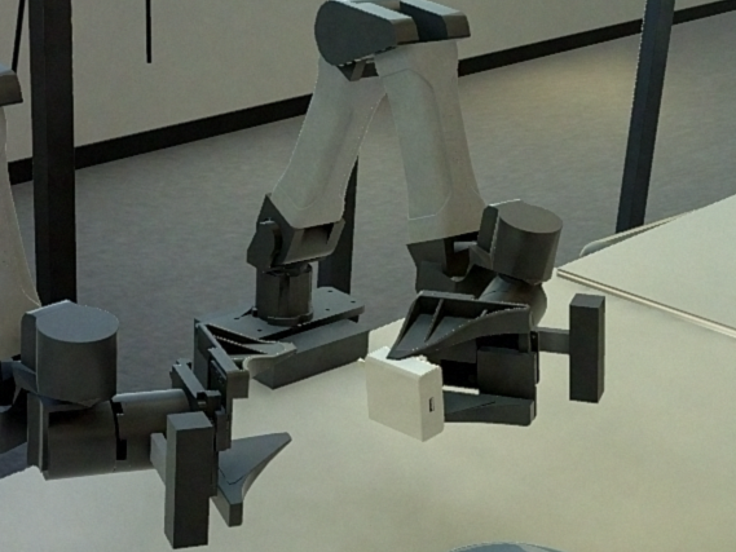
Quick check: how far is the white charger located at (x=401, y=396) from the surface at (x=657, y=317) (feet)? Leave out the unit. 2.4
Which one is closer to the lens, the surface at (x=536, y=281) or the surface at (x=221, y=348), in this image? surface at (x=221, y=348)
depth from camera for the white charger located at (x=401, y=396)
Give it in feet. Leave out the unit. 3.7
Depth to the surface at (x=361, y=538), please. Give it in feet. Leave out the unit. 4.1
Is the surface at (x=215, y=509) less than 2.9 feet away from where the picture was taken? No
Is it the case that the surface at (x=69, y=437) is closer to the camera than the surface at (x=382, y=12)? Yes
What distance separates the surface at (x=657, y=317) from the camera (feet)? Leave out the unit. 5.8
